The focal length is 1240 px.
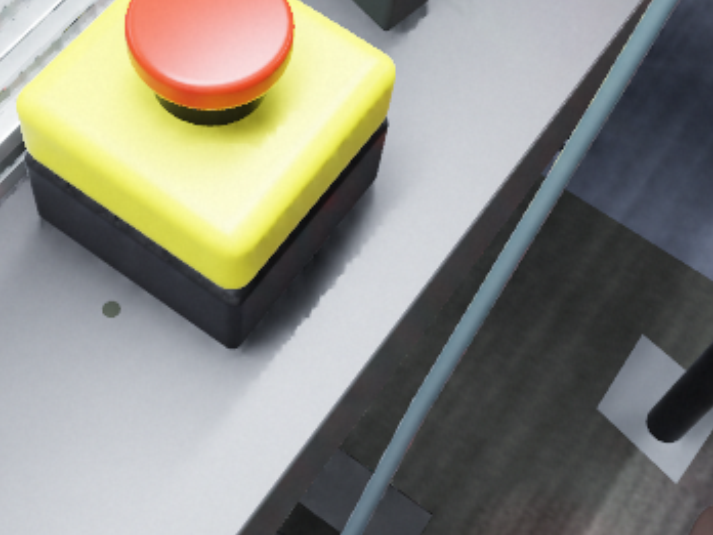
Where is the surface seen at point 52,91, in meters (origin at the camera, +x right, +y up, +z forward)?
(-0.075, 0.043, 0.301)

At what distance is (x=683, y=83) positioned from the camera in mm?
1448

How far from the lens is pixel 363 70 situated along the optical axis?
31.3 cm

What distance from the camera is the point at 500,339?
4.200 feet

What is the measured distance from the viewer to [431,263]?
361mm

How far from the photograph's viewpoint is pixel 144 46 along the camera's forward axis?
281 mm

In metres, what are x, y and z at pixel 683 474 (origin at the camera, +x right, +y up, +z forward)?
(0.322, -0.203, 1.236)

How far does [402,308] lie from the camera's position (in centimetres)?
35.4

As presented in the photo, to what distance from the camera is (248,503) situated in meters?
0.325

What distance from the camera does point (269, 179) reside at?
0.296m

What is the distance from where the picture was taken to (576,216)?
1.354 meters

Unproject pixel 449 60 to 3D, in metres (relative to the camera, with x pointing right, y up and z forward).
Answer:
(0.030, 0.066, 0.394)
